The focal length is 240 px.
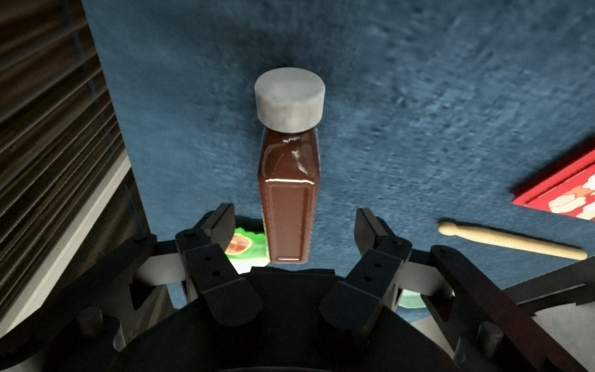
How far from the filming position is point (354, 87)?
161mm

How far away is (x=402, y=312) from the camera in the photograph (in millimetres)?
578

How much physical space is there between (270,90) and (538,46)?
6.27 inches

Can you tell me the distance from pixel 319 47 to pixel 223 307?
5.60 inches

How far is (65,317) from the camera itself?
2.52 inches

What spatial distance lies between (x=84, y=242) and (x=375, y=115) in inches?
25.12

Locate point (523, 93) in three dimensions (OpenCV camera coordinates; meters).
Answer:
(0.153, -0.062, 0.164)

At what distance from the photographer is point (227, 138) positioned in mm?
193

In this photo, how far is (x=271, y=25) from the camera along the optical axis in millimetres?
135

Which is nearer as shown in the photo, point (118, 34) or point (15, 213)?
point (118, 34)

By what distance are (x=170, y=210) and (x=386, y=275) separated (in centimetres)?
25.3

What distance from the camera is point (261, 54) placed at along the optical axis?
14.6 centimetres

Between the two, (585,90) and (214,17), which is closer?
(214,17)

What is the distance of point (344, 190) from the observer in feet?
0.792

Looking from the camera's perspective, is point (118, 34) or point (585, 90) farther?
point (585, 90)

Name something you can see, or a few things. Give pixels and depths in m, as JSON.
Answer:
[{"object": "wooden stick", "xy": [580, 254], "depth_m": 0.320}, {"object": "brown bottle", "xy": [286, 154], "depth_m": 0.138}]

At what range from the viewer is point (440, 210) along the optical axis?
10.45 inches

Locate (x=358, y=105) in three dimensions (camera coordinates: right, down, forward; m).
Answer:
(0.043, -0.056, 0.171)
